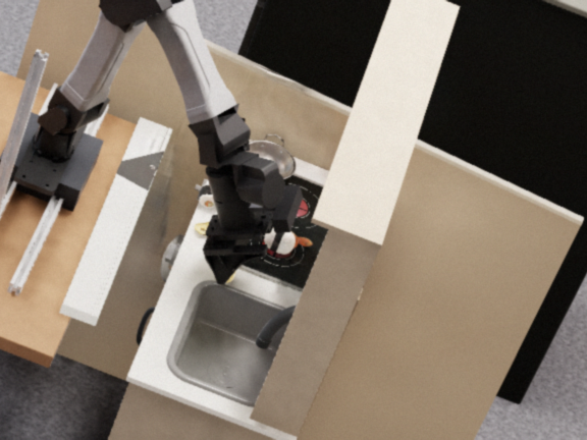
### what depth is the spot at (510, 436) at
about 5.38 m

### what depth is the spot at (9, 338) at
about 4.34 m

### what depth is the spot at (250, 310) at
about 4.49 m

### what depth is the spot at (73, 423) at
about 5.07 m

